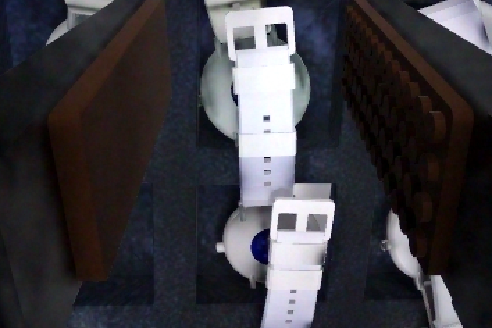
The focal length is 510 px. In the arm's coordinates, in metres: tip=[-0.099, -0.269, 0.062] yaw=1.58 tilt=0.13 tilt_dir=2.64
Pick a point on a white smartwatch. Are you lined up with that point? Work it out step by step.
White smartwatch: pixel (305, 267)
Where the gripper would land: (236, 2)
Gap right in the image: about 0.026 m
Gap up in the image: about -0.108 m
Image right, in the arm's axes = (cos(yaw), sin(yaw)) = (cos(1.58), sin(1.58)) = (-0.009, 1.000)
Image up, in the arm's axes = (-sin(yaw), cos(yaw)) = (-1.000, -0.009)
Move = gap right * image right + gap up * image up = 0.026 * (-0.009, 1.000) + (-0.108) * (-1.000, -0.009) = (0.108, 0.027) m
Goal = tip + move = (-0.099, -0.269) + (0.108, 0.027) = (0.009, -0.242) m
Distance to move = sqrt(0.108^2 + 0.027^2) = 0.111 m
Lined up (within 0.02 m)? 0.111 >= 0.02, so no
